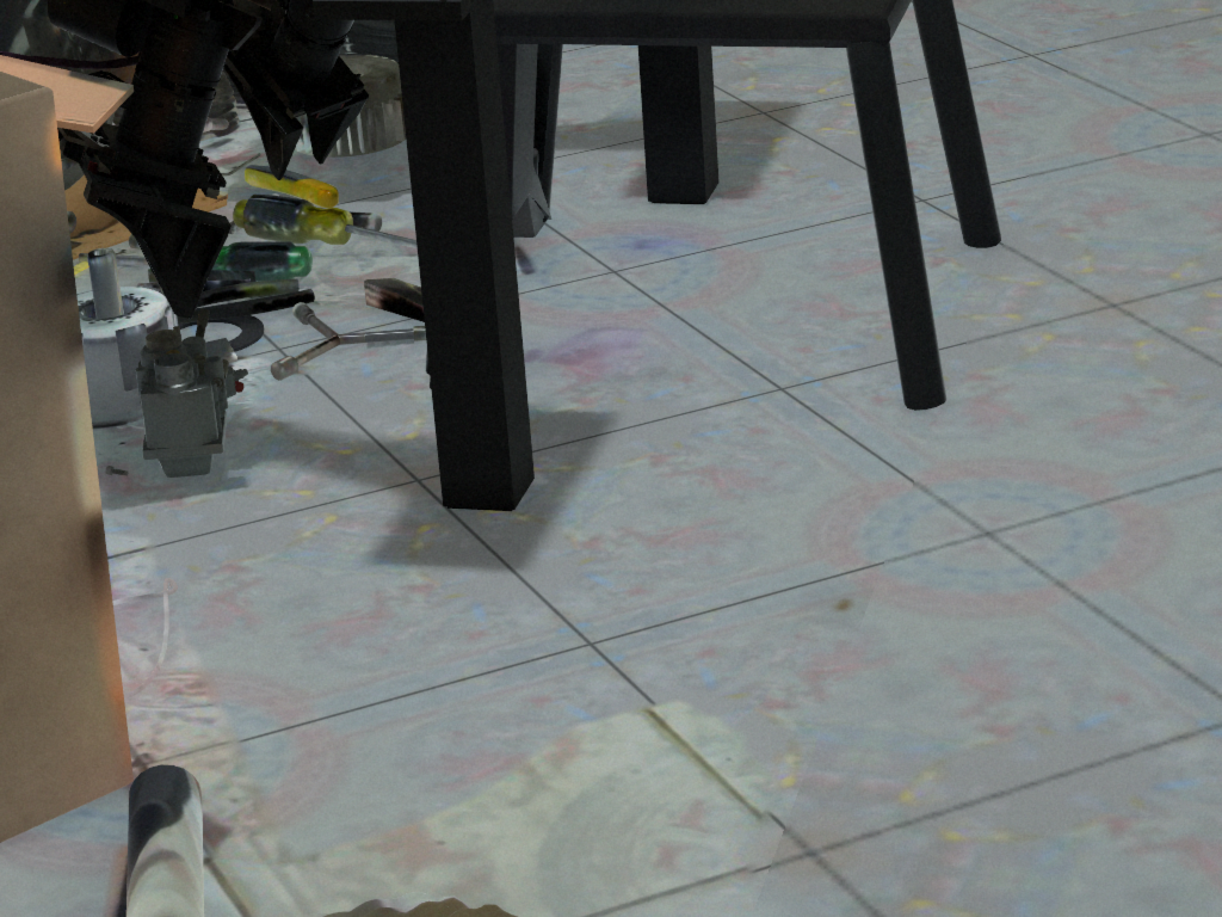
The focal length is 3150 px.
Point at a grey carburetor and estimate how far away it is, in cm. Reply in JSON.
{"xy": [192, 402], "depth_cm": 224.2}
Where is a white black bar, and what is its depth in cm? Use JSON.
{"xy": [179, 871], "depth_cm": 170.9}
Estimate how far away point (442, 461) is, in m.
2.186
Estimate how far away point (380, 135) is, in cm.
291.8
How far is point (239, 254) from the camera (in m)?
2.623
